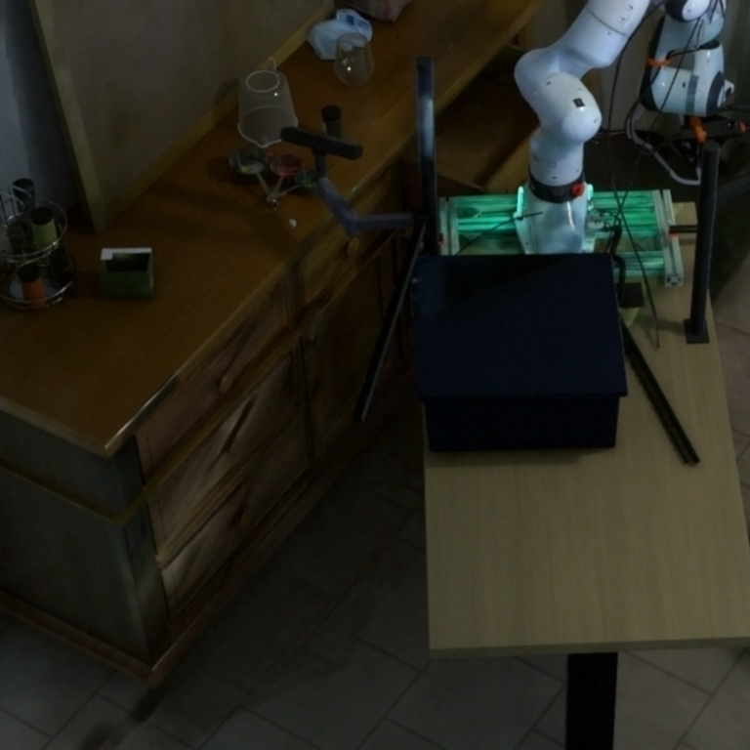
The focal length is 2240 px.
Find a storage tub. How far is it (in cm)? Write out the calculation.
Pixel: (552, 312)
Edge pixels: (414, 353), (622, 349)
Size in pixels = √((622 − 414)² + (353 − 349)²) = 208 px
True size ≈ 40.6 cm
Distance from the camera = focal length × true size ÷ size in pixels = 2240 × 40.6 ÷ 208 = 437.2 cm
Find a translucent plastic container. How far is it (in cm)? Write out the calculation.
Pixel: (265, 121)
Edge pixels: (254, 70), (272, 143)
Size in pixels = √((272 − 254)² + (143 − 70)²) = 75 px
True size ≈ 16.3 cm
Distance from the camera = focal length × true size ÷ size in pixels = 2240 × 16.3 ÷ 75 = 486.8 cm
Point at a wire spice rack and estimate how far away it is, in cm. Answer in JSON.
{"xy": [49, 281], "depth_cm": 461.4}
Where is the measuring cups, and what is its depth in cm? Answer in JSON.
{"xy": [244, 153], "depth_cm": 487.5}
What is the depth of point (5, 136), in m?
4.530
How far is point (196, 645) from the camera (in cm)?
506.8
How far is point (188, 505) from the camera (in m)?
4.781
